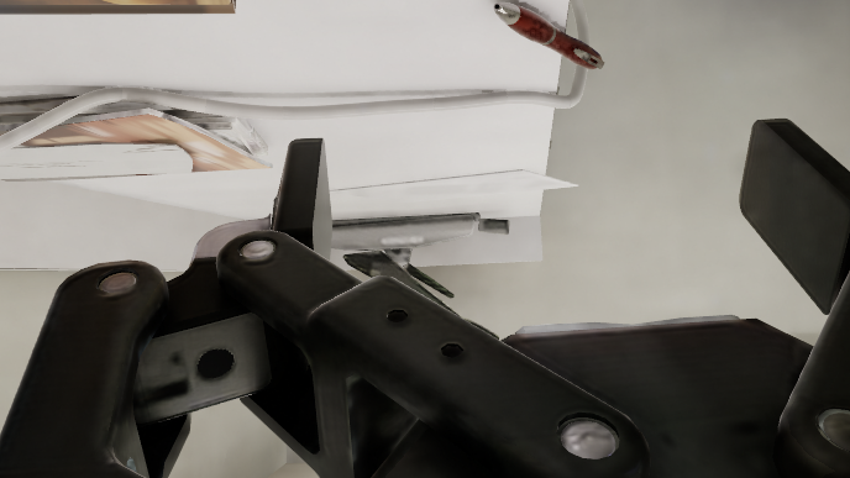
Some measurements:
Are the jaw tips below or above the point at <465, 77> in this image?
Below.
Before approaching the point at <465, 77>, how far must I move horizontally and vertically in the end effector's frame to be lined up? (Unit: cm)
2.4 cm to the right and 11.2 cm down.
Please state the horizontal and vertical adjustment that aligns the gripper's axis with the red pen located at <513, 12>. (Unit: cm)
3.2 cm to the right and 3.1 cm down.
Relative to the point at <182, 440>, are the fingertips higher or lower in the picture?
Higher.
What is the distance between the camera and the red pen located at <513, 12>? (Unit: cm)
37.3 cm.
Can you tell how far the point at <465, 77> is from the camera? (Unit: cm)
52.6 cm.
